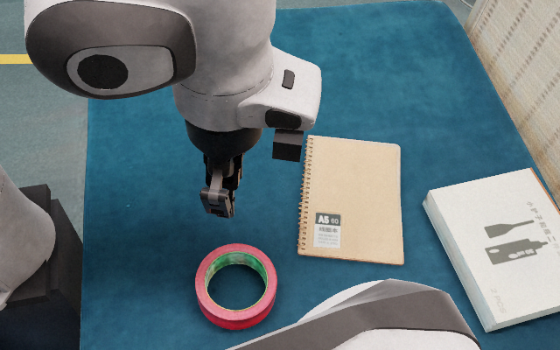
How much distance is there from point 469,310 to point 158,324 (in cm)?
40.8

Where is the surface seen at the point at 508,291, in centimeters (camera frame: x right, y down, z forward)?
(29.5, 15.1, 67.1)

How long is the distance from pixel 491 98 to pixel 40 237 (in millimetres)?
756

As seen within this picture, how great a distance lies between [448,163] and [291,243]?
294mm

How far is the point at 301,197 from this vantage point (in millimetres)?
778

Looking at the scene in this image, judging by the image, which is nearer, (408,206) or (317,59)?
(408,206)

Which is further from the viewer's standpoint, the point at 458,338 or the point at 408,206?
the point at 408,206

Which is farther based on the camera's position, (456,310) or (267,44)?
(267,44)

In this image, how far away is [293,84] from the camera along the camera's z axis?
1.464 ft

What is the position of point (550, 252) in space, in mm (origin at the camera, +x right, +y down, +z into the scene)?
(368, 105, 708)

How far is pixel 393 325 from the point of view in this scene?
19.6 cm

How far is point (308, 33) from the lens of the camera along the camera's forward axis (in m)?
0.98

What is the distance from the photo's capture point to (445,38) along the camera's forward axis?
1.00 m

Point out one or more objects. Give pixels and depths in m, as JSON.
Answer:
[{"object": "white cardboard box", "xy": [504, 243], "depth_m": 0.711}, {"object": "pink tape roll", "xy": [205, 268], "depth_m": 0.666}, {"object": "brown spiral notebook", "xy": [347, 206], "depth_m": 0.768}]

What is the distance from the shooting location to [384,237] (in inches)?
29.25

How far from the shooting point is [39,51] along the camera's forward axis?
33.8 cm

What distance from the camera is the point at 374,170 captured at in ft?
2.65

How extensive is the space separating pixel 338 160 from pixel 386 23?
35.9 centimetres
